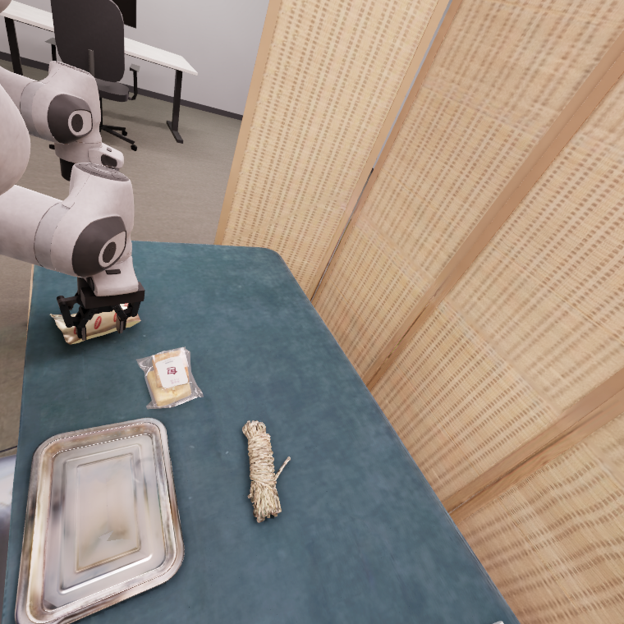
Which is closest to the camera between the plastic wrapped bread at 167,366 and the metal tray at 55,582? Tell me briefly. The metal tray.
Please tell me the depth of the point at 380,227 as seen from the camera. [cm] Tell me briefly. 124.4 centimetres from the camera.
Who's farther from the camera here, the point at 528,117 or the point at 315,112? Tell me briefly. The point at 315,112, it's more distant.
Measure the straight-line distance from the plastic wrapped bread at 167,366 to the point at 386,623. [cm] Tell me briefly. 57.1 centimetres or so.
